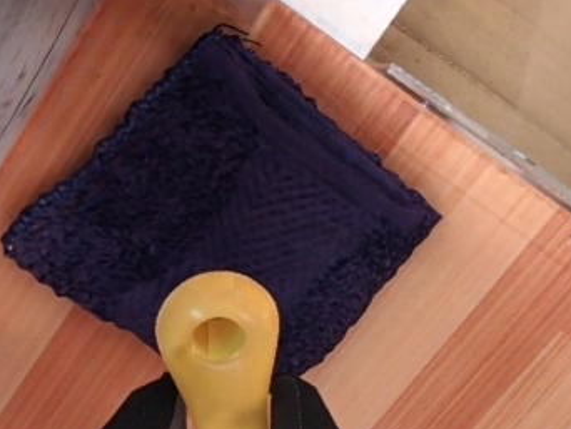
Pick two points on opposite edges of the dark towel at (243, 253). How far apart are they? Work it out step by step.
True size ≈ 10.2 cm
Endpoints: (113, 131), (339, 343)
Apparent size = sqrt((339 - 113)^2 + (343 - 131)^2) = 310 px
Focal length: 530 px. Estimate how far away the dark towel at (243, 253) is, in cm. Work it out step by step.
Depth = focal length * true size / apparent size = 530 * 10.2 / 310 = 17.4 cm
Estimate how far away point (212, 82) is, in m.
0.16
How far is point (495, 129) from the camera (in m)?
0.28
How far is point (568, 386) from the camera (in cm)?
19.5
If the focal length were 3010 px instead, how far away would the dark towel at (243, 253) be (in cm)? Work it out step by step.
Depth = focal length * true size / apparent size = 3010 * 10.2 / 310 = 99.0 cm
